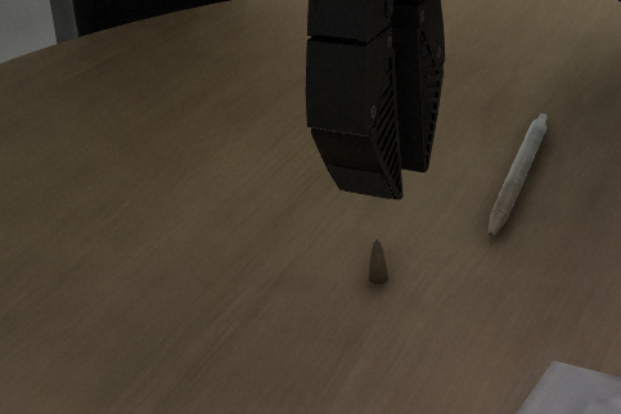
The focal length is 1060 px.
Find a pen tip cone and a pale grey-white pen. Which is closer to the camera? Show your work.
Pen tip cone: at (382, 277), depth ≈ 47.5 cm
Pale grey-white pen: at (534, 130), depth ≈ 59.1 cm
Comparison: 47.5 < 59.1
Closer: pen tip cone
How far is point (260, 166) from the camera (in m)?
0.590
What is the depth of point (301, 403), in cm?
40.6
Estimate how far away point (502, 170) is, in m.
0.570
